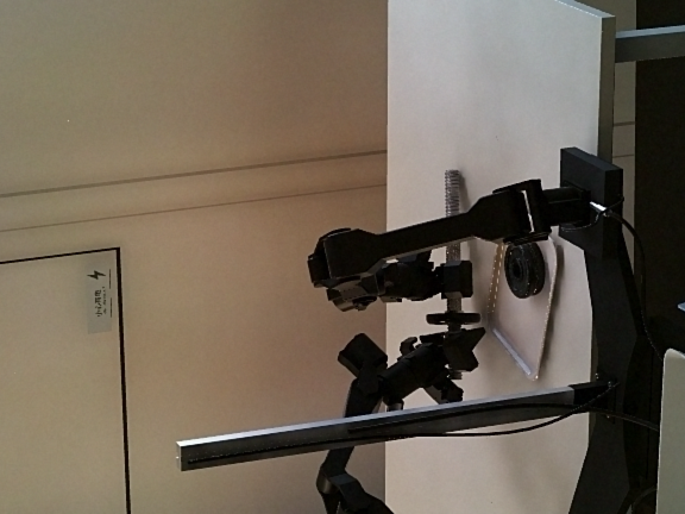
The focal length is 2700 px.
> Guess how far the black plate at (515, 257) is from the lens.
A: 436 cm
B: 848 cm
A: 436 cm
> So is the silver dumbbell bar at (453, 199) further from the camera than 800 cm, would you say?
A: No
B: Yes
A: No
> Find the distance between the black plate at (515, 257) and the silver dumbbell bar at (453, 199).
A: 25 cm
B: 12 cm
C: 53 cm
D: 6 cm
A: 25 cm
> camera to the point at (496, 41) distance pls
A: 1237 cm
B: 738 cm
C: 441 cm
C: 441 cm
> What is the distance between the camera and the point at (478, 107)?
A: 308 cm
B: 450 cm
B: 450 cm
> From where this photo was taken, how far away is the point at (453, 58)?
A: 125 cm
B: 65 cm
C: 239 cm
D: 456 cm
D: 456 cm
